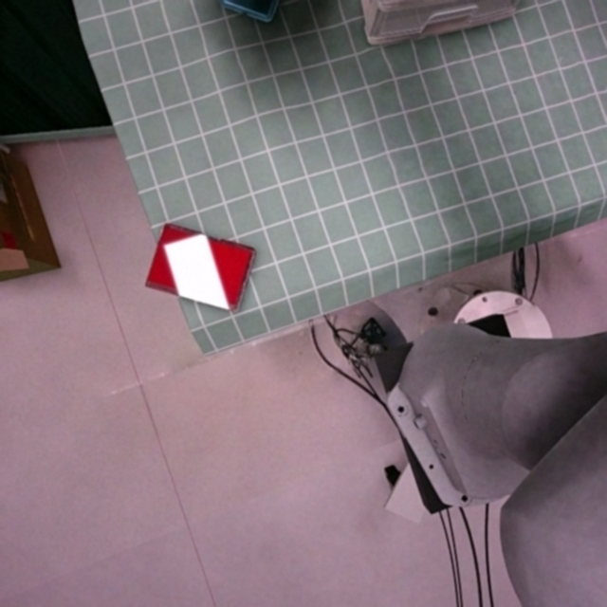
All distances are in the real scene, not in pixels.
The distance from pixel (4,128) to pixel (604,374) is 145 centimeters.
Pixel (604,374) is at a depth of 26 centimeters.
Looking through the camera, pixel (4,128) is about 114 centimeters away.
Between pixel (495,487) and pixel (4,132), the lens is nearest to pixel (495,487).
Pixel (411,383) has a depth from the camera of 47 centimeters.
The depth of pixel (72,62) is 92 centimeters.
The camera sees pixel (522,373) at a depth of 30 centimeters.
